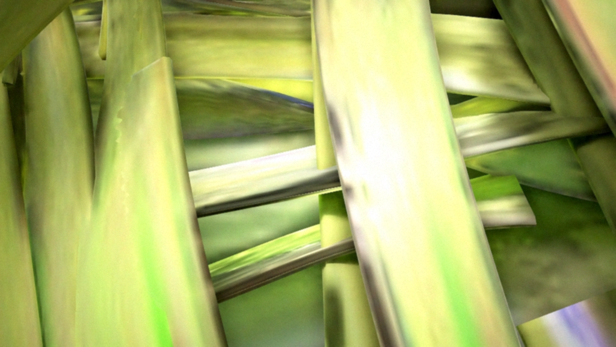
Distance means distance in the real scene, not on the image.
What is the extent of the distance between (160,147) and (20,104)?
0.193 feet

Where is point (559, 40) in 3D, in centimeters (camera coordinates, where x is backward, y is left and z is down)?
(-16.8, -6.4, -3.4)

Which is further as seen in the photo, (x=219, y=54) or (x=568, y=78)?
(x=219, y=54)

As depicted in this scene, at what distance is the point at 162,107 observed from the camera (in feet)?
0.581

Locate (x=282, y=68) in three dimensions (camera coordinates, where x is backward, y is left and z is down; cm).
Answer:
(-19.0, 0.7, -3.0)

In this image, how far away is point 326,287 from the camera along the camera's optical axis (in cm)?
16.9

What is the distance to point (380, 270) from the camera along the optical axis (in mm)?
155

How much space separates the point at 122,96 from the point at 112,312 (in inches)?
2.39

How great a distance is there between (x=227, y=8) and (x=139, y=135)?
0.053m

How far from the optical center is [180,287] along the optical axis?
0.551 feet

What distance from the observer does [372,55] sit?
16.8 centimetres

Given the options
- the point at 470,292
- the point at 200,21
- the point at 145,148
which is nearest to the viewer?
the point at 470,292

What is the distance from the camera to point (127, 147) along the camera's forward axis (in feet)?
0.597

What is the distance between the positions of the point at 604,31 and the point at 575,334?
7.1 cm

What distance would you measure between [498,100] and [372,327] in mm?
71

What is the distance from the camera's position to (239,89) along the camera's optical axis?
0.199 meters

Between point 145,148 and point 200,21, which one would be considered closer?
point 145,148

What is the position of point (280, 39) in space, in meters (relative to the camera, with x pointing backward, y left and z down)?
(-0.197, 0.008, -0.040)

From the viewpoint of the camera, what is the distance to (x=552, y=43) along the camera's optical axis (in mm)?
169

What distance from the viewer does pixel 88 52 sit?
20.8 centimetres

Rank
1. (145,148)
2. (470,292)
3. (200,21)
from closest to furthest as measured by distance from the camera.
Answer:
(470,292), (145,148), (200,21)

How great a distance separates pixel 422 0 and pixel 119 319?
0.114 m
